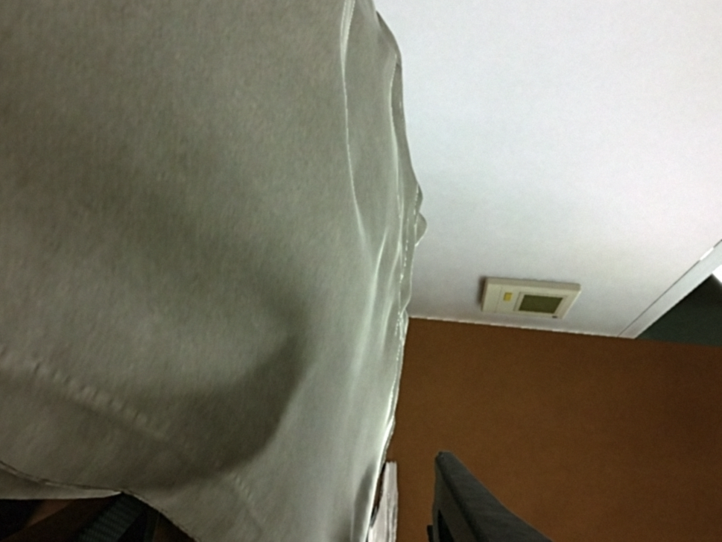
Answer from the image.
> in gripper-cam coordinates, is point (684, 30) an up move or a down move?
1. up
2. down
1.
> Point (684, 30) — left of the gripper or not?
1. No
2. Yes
1.
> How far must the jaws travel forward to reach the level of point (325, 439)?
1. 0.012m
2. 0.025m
2.
